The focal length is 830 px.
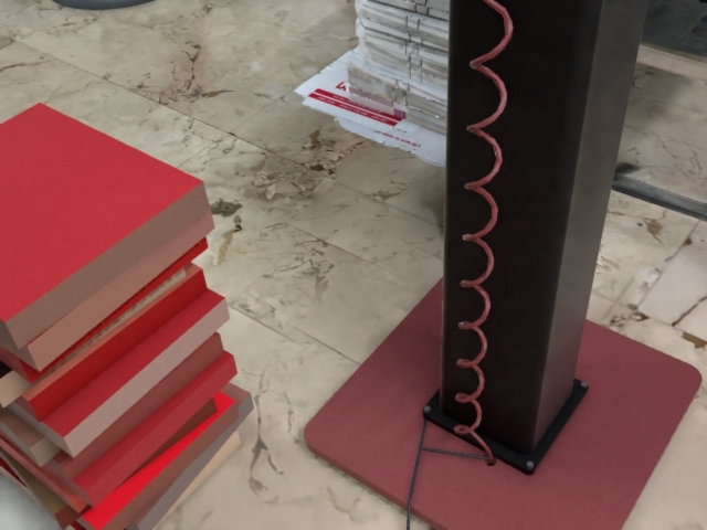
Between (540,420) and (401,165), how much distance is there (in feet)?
2.627

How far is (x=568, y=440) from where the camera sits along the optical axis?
124.9 centimetres

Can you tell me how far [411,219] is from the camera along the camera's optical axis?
66.88 inches

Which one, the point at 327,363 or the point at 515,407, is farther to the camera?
the point at 327,363

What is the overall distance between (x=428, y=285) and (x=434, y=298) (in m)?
0.078

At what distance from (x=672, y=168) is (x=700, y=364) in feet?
1.802

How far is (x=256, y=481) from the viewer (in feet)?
4.152

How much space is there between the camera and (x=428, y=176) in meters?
1.801

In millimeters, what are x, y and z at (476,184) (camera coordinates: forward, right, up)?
(868, 129, 84)

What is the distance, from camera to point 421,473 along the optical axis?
1.221m

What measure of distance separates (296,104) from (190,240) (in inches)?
45.47

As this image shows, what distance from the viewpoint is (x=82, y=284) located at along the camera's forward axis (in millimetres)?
836

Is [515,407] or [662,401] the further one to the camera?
[662,401]

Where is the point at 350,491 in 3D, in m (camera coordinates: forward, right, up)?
(1.243, -0.004, -0.340)

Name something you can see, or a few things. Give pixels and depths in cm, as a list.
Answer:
- white flat box [420,146]: 188.1 cm
- white flat boxes [333,87]: 208.5 cm

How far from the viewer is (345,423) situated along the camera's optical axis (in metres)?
1.294

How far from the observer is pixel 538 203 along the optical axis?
0.912 metres

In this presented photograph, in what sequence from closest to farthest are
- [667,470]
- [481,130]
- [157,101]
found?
[481,130]
[667,470]
[157,101]
